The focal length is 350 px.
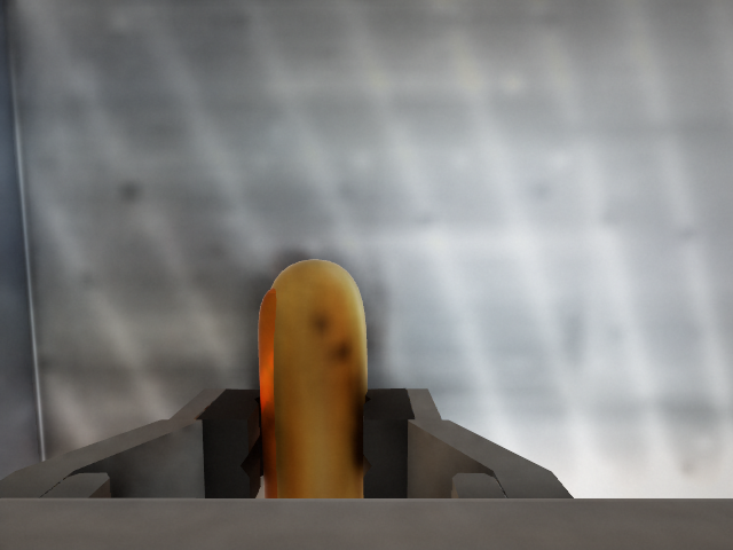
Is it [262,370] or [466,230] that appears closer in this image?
[262,370]

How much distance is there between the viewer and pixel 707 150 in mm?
95

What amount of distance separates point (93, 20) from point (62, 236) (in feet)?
0.19

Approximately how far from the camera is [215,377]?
0.10 meters

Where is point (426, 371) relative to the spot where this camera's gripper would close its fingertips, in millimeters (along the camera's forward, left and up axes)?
(17, -28, 6)

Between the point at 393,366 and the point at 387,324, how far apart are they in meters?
0.01

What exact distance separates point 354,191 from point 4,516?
0.08 metres

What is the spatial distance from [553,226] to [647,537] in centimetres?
8.4

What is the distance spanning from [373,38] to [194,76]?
0.160ft

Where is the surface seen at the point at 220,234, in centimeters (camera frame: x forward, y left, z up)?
(9.7, 4.0, 1.1)

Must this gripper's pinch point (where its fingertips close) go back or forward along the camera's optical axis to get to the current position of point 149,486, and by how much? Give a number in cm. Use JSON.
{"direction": "back", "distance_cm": 2.8}

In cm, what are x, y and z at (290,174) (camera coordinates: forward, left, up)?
(9.6, 2.1, 2.7)

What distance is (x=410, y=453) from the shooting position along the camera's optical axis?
6.3 cm

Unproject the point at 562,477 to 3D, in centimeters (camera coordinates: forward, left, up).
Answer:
(10.3, -5.7, -5.9)

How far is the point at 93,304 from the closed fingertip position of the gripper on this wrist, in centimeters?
7.2

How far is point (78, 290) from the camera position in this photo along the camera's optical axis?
98mm

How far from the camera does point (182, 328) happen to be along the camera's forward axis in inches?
3.90

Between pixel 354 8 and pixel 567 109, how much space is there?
63 millimetres

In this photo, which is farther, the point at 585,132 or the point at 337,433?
the point at 585,132

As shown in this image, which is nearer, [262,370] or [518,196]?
[262,370]

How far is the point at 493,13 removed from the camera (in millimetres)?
93

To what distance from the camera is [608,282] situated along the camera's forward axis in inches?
3.87

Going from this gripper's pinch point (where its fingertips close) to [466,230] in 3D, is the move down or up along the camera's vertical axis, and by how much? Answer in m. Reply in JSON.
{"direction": "up", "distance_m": 0.046}

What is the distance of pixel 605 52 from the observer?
0.09m

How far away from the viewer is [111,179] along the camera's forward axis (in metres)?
0.10
